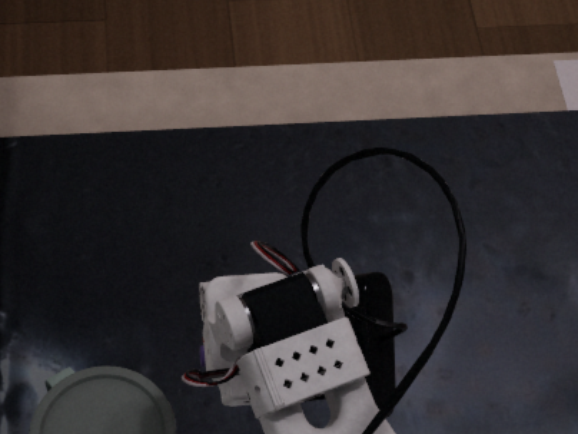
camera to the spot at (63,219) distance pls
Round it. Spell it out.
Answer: Eighty-three centimetres
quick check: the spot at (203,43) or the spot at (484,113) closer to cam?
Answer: The spot at (484,113)
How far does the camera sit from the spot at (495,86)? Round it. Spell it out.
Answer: Ninety-three centimetres
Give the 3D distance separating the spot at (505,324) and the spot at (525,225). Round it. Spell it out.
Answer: Nine centimetres
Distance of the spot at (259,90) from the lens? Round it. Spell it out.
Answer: Ninety-one centimetres
